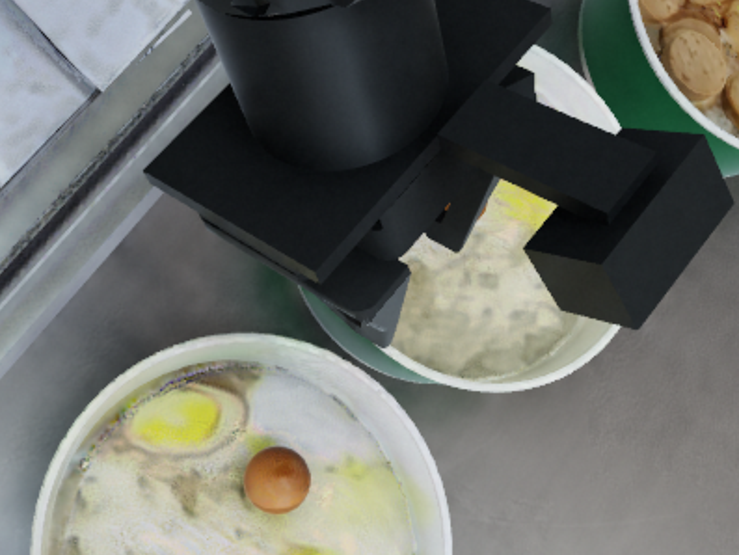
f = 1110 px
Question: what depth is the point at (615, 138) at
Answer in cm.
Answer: around 26.0 centimeters

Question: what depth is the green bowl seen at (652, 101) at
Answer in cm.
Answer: around 54.9 centimeters

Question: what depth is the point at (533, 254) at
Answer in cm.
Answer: around 26.1 centimeters

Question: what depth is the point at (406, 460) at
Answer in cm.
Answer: around 45.7 centimeters

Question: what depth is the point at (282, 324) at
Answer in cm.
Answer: around 50.7 centimeters

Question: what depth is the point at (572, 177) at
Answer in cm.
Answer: around 25.6 centimeters

